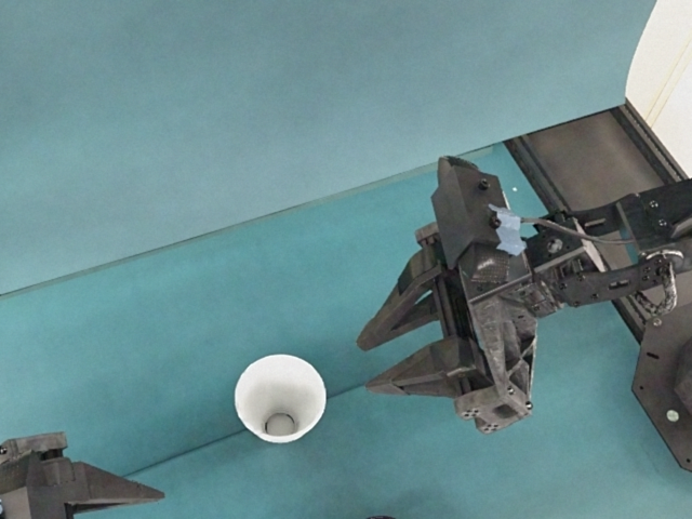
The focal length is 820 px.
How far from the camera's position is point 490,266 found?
1.498 ft

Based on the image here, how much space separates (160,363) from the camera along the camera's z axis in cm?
83.0

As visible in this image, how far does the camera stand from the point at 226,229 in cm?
91.7

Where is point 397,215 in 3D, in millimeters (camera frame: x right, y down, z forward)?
(59, -51, 949)

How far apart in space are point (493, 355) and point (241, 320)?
15.68 inches

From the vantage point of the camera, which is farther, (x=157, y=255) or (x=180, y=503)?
(x=157, y=255)

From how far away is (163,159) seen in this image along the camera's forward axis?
2.672 ft

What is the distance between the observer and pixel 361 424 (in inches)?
31.90

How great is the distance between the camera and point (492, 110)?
96.3 cm

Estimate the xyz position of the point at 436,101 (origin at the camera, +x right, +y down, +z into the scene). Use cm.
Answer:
(10.0, -17.6, 91.4)

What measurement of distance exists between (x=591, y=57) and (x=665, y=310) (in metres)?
0.55

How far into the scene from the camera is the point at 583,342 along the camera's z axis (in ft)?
2.88

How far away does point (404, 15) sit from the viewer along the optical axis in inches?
31.03

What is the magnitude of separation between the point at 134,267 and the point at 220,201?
0.12m

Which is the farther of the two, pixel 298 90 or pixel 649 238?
pixel 298 90

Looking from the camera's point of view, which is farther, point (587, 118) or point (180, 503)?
point (587, 118)

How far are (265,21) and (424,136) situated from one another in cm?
28.4
